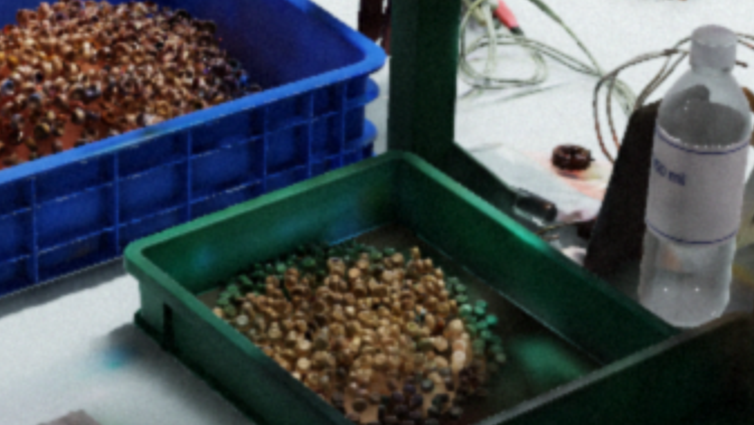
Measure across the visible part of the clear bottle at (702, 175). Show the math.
Physical size ≈ 6.5 cm
Edges: (651, 169), (744, 181)
Apparent size = sqrt((744 - 651)^2 + (181 - 169)^2) = 94 px
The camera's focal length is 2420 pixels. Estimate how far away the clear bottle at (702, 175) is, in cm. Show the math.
Distance = focal length * physical size / apparent size = 2420 * 6.5 / 94 = 167.3 cm
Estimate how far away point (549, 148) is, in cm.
193.4
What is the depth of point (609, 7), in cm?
216.4
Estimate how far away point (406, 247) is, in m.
1.777
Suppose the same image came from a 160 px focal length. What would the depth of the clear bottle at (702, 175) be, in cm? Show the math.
Distance = focal length * physical size / apparent size = 160 * 6.5 / 94 = 11.1 cm
